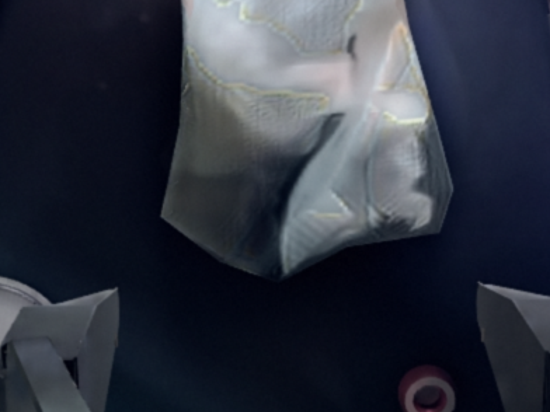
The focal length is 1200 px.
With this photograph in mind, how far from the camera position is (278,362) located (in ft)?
1.031

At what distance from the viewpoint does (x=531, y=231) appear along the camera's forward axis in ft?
1.010

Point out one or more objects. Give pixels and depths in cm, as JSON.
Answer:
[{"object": "crumpled white tissue", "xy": [260, 112], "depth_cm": 28.4}, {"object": "small pink ring", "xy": [431, 386], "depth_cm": 31.5}]

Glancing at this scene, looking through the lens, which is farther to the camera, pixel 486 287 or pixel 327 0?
pixel 327 0

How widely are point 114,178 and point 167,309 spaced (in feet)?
0.121

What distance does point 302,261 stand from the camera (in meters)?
0.302

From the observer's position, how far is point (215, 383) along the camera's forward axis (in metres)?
0.315

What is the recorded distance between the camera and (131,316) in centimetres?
31.0

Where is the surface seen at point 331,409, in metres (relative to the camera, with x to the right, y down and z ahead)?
(0.015, 0.054, 0.318)

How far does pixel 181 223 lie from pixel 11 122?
50 millimetres

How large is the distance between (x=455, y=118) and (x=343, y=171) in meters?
0.033

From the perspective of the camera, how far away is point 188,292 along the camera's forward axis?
30.9 centimetres

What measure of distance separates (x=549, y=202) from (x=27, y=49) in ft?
0.443

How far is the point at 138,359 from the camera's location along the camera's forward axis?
31.3 centimetres

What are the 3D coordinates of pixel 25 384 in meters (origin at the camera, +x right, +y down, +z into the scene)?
(-0.029, 0.021, 0.138)

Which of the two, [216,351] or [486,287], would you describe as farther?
[216,351]

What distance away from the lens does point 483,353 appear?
315mm
